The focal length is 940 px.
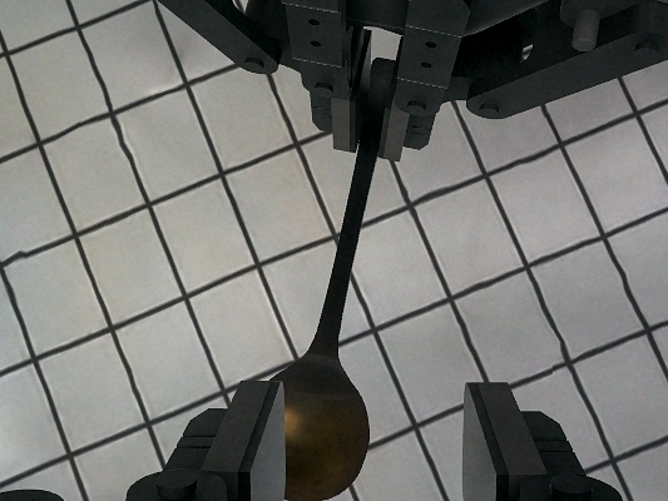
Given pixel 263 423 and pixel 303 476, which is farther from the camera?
pixel 303 476

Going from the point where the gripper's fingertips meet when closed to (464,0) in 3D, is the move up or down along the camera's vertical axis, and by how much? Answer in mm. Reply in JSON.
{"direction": "up", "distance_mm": 81}

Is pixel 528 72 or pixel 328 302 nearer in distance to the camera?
pixel 528 72

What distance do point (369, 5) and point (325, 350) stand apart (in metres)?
0.099

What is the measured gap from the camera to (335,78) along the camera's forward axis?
0.778ft

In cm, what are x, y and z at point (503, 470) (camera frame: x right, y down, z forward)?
(2.2, 2.8, 12.2)

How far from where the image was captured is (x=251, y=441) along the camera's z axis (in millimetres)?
131

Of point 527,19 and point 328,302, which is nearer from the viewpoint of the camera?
point 527,19

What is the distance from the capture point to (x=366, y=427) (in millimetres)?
255

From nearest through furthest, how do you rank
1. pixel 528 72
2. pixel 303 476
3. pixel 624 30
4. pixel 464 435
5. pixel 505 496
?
pixel 505 496, pixel 464 435, pixel 624 30, pixel 528 72, pixel 303 476

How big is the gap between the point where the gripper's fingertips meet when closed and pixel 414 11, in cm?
8.7

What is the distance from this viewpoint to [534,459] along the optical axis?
12.5cm

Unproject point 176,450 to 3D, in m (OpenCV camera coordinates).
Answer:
(-0.023, 0.029, 0.138)

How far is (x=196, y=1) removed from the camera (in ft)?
0.711

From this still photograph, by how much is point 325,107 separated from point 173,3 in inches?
2.37

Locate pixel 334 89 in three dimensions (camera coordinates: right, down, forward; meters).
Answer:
(0.000, -0.041, 0.243)

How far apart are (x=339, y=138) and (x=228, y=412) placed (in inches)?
5.70

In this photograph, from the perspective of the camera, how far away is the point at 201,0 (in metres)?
0.216

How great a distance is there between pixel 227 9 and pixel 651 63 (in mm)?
96

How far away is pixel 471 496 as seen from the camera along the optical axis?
147 millimetres

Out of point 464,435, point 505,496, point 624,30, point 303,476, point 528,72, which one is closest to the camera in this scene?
point 505,496

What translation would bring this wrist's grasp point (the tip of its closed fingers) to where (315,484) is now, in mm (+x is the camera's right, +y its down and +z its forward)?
(-11, 29, 95)

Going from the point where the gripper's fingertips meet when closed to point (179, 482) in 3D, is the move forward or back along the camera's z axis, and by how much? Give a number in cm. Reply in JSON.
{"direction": "back", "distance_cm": 4.0}

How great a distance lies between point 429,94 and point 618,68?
0.048 m

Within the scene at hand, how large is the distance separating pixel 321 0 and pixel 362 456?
12.1cm

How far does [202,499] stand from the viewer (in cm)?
11.3

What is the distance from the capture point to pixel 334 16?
0.658 ft
